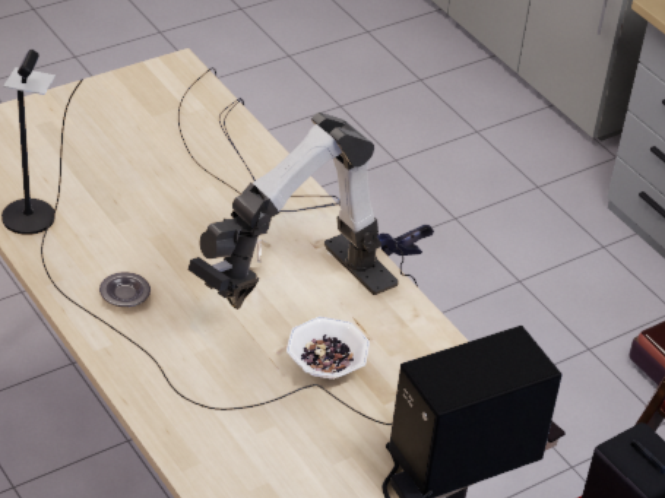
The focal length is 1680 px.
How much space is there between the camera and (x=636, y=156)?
4.941 metres

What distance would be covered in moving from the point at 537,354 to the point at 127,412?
0.831m

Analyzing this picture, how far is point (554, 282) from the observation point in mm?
4897

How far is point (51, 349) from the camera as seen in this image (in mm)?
4545

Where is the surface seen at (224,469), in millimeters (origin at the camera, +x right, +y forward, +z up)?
(-212, 3285, -433)

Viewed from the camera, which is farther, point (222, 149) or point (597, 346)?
point (597, 346)

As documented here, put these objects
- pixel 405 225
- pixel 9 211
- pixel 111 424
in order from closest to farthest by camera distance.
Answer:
pixel 9 211 → pixel 111 424 → pixel 405 225

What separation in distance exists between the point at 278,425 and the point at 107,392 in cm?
35.8

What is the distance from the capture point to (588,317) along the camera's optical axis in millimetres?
4795

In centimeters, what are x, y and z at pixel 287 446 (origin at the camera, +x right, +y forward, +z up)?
(-9.0, 334.3, -39.4)

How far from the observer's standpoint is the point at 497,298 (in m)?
4.828

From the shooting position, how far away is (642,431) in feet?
11.737

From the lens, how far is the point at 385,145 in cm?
533.3

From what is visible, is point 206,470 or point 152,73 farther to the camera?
point 152,73

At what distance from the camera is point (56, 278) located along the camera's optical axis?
12.016 ft

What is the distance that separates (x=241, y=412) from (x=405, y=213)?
1785 mm

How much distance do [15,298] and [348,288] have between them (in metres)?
1.347
